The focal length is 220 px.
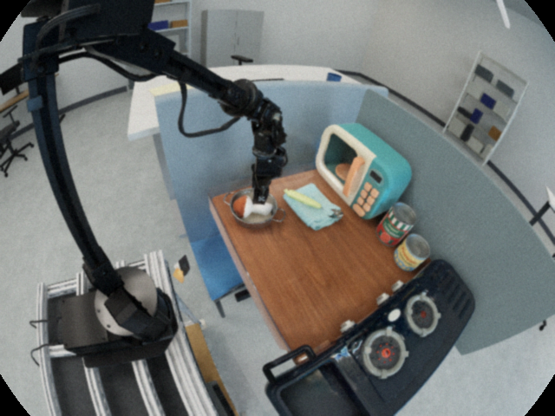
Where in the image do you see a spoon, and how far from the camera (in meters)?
[298, 196], 0.508 meters

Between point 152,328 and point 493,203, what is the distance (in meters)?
0.621

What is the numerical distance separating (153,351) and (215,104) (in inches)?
19.61

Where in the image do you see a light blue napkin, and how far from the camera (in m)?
(313,217), 0.485 m

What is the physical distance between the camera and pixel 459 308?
321 mm

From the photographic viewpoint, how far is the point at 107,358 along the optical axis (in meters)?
0.227

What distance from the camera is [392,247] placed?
469mm

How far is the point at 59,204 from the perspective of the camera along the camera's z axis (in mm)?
108

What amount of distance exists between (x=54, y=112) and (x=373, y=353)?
0.441 meters

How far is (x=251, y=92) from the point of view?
23.3 centimetres

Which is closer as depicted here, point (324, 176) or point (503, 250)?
point (503, 250)

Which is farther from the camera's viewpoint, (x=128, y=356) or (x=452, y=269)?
(x=452, y=269)

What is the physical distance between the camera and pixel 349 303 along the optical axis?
0.371 metres

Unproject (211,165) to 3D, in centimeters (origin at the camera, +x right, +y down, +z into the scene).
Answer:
(-16.6, -10.7, 53.3)

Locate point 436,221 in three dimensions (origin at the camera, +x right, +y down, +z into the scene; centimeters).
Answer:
(37.1, 3.1, 42.8)

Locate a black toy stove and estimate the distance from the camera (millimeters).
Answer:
(407, 330), 293 millimeters

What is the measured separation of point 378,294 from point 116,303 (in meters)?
0.432

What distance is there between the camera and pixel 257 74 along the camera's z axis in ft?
3.784

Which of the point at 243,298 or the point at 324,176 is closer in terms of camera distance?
the point at 324,176

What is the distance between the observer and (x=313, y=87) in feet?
1.787
